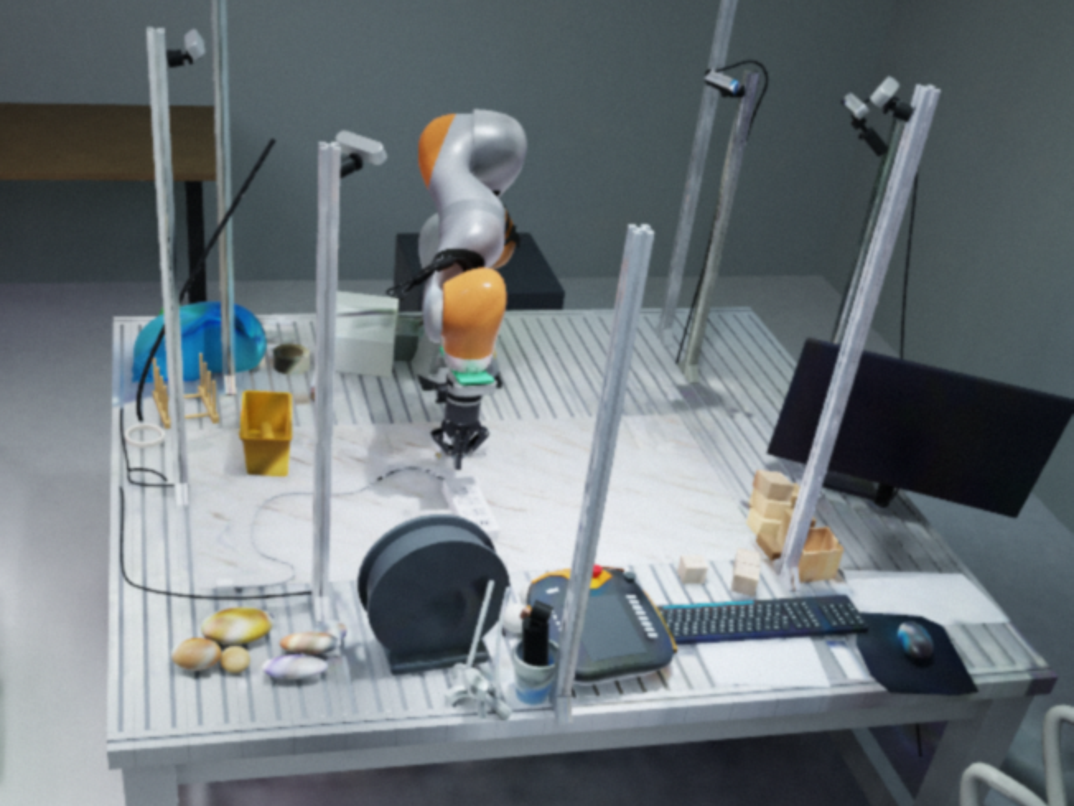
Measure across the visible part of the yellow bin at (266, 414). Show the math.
Real size: about 12.1 cm
Edge pixels: (239, 433), (292, 433)
Size in the image = 292 - 239 = 53 px
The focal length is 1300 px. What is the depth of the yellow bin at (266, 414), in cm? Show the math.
Depth = focal length * real size / size in the image = 1300 * 12.1 / 53 = 296.8 cm
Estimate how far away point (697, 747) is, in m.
3.39
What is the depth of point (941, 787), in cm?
276.3
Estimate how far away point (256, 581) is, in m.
2.59
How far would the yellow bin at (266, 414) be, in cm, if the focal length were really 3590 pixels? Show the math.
Depth = focal length * real size / size in the image = 3590 * 12.1 / 53 = 819.6 cm
